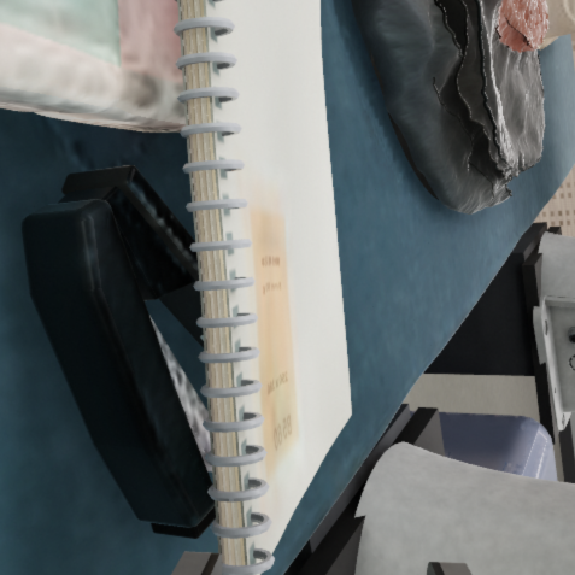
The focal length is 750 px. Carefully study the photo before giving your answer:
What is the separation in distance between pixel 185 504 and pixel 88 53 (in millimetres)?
137

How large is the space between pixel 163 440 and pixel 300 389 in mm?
65

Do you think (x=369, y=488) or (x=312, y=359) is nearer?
(x=312, y=359)

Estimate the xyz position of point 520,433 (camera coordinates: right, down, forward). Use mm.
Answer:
(215, 135, 694)

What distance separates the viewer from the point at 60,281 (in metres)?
0.213

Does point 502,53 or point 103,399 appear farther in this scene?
point 502,53

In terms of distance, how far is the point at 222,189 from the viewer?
0.657 ft

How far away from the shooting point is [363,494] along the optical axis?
39.6cm

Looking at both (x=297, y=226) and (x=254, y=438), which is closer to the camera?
(x=254, y=438)

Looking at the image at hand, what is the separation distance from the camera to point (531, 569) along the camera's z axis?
0.350 m

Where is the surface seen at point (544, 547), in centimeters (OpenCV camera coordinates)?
(12.0, 12.1, 35.3)

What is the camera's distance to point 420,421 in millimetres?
475

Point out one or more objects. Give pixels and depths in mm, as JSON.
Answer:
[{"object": "black stapler", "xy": [133, 233], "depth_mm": 226}]

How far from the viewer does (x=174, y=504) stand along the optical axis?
241 millimetres

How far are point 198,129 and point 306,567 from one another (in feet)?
0.782

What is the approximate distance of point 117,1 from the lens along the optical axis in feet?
0.650

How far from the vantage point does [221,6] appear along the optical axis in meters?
0.207

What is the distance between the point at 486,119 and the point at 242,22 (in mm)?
266
